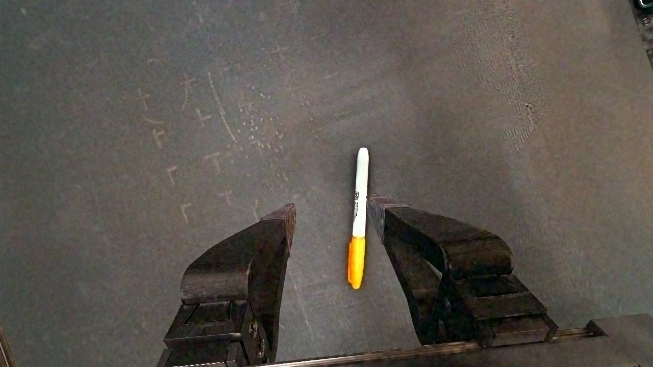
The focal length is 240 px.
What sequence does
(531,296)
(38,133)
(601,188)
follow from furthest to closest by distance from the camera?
1. (38,133)
2. (601,188)
3. (531,296)

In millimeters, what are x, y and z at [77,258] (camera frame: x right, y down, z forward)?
(-278, 83, 270)

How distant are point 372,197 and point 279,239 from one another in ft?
0.202

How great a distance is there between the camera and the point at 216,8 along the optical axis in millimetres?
248

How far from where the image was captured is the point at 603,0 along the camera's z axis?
0.222 meters

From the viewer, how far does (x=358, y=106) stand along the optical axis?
0.242m

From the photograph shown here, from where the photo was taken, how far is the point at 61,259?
0.272m

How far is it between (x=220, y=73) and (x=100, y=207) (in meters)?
0.197

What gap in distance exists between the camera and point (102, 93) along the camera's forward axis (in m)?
0.260

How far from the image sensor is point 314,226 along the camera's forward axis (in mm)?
250

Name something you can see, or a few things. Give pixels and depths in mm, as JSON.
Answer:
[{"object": "white pen", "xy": [357, 224], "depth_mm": 235}, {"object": "orange cylinder", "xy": [356, 246], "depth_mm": 235}]

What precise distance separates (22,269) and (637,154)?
0.651 meters

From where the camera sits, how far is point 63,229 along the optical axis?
10.62 inches

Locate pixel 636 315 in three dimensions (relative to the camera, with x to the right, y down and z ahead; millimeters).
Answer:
(80, 34, 63)

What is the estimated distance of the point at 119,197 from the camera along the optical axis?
0.264 meters

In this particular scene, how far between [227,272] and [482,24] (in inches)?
11.73

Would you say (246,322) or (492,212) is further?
(492,212)

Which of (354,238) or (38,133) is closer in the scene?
(354,238)
